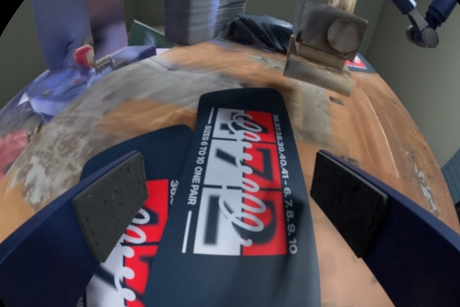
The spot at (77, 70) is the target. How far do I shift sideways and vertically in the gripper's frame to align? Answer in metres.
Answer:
0.336 m left, 0.147 m up
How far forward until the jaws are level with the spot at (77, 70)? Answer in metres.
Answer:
0.253 m
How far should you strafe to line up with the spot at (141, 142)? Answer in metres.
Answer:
0.064 m left
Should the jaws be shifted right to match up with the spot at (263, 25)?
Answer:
yes
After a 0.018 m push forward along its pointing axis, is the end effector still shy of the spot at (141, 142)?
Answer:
yes
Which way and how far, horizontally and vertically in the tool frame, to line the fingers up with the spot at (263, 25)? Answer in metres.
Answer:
0.069 m right, 0.197 m up
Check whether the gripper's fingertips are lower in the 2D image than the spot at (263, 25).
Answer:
yes
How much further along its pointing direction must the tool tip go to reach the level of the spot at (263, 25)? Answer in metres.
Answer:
0.284 m
